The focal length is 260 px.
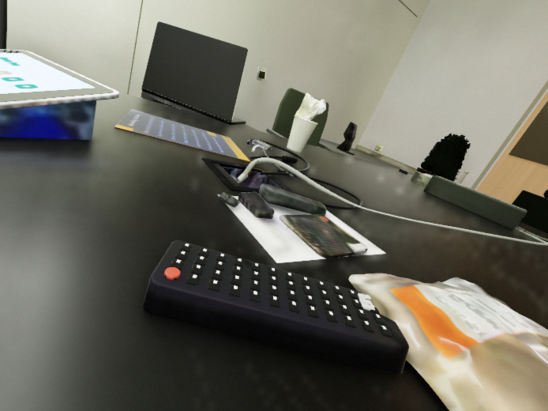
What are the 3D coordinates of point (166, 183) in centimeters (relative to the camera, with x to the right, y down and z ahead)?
(-13.3, -2.6, 29.8)

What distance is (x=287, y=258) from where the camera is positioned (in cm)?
25.2

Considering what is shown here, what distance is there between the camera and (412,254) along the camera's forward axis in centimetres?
40.6

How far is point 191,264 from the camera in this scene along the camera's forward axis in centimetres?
16.5

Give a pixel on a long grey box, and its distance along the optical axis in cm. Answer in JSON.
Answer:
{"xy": [470, 202], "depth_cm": 110.2}

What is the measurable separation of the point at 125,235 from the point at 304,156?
0.773 metres

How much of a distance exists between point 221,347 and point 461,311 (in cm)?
18.1

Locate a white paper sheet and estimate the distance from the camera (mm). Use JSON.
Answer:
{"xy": [275, 241], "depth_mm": 272}

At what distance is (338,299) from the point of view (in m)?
0.194

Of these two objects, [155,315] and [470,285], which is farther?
[470,285]

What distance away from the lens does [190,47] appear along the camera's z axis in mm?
953

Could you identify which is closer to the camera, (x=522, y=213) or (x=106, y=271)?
(x=106, y=271)

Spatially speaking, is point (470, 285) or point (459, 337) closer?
point (459, 337)

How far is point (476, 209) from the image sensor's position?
1.091 m

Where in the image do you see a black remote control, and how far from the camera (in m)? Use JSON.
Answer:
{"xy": [225, 287], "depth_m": 0.159}

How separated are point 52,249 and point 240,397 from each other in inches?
5.56

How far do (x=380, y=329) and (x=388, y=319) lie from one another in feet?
0.063

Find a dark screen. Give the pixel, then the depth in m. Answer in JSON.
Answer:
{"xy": [180, 54], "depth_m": 0.953}

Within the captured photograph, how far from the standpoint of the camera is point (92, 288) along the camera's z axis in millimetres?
138

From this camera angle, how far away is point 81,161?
0.265 metres

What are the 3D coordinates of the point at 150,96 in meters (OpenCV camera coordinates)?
(-0.464, -0.398, 0.901)

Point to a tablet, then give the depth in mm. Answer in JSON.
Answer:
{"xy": [46, 91], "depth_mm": 265}
